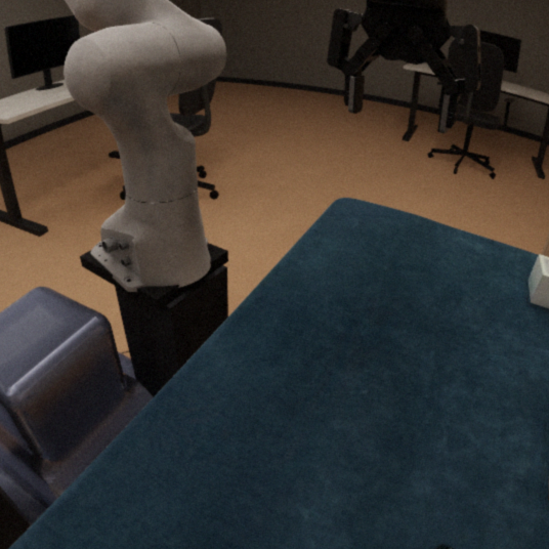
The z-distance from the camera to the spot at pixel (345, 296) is 68.1 cm.
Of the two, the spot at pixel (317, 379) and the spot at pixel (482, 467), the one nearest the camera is the spot at pixel (482, 467).
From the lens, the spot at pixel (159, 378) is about 78.0 cm away.
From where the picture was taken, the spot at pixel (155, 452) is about 43.2 cm away.
